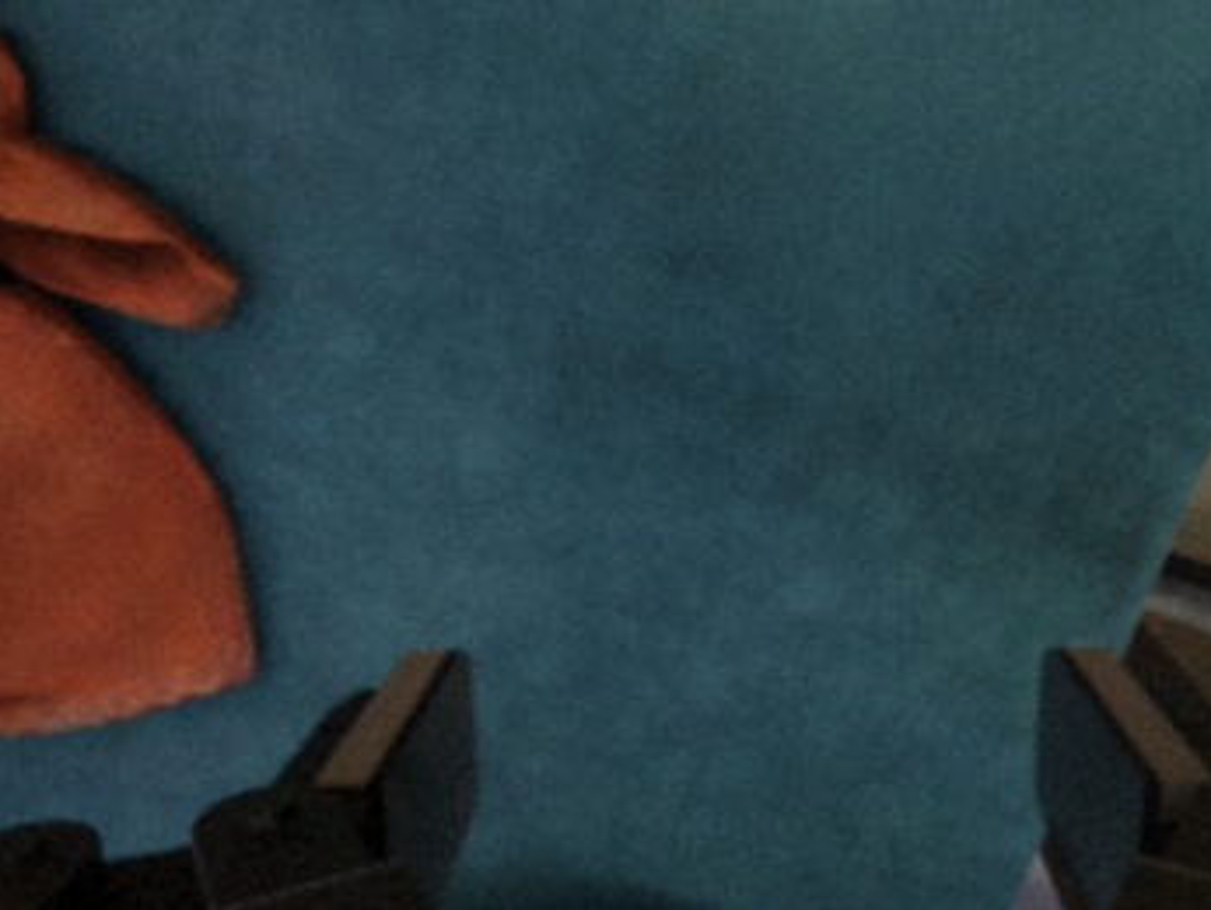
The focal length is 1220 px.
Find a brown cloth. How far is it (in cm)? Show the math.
Position in the image: (110, 593)
Endpoints: (42, 140), (42, 734)
Apparent size = 734 - 140 = 594 px
Actual size ≈ 15.8 cm
Depth = focal length · actual size / apparent size = 1220 · 15.8 / 594 = 32.5 cm
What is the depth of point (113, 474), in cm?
31.4
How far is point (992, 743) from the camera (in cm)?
35.0
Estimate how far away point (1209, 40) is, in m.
0.298
